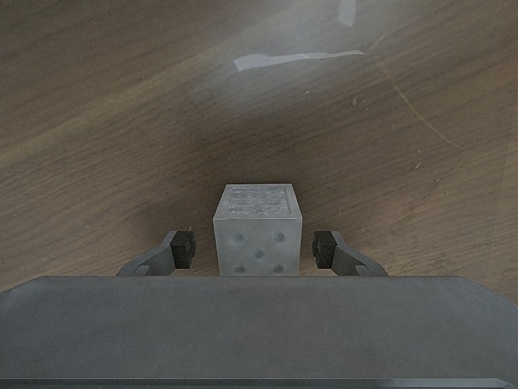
The spot at x=517, y=209 sits on which side of the fingers, left or right? Answer: Right!
Say whether I should move up or down, in my camera's view, to point at the spot at x=517, y=296. Answer: Shift down, then it points at the spot at x=517, y=296.
I need the approach-axis distance from the fingertips to the spot at x=509, y=248. Give it in centimeters. No need to be exact. Answer: 4 cm.
How should I move — left/right, up/down — so the gripper aims at the spot at x=509, y=248 in centimeters? No need to be exact. Answer: Move 24 cm right and 4 cm down to align with the spot at x=509, y=248.
Where along the depth axis is the spot at x=517, y=209, counting from the camera in centimeters? No need to be exact. Answer: Close to 18 cm.
So how far away from us is the spot at x=517, y=296 in this picture in centimeters? No need to be exact. Answer: Estimated at 23 cm.
